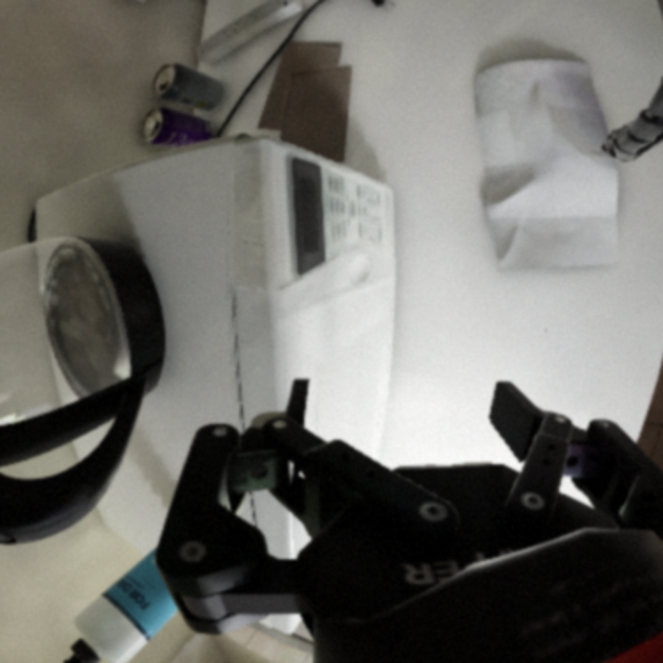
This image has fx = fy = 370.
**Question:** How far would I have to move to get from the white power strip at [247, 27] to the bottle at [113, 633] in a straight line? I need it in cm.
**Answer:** Around 81 centimeters, point to point.

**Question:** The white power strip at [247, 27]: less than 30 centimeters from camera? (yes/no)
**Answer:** No.

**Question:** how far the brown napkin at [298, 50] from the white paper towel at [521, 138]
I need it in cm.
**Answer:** Estimated: 37 centimeters.

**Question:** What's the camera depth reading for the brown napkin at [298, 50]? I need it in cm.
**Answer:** Roughly 47 centimeters.

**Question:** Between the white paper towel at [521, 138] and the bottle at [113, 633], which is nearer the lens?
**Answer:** The bottle is closer to the camera.

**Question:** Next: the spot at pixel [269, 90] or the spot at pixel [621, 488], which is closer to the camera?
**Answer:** The spot at pixel [621, 488], by the look of it.

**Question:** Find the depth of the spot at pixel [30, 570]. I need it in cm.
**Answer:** Depth: 34 centimeters.

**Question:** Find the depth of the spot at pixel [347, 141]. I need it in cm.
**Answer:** Close to 48 centimeters.

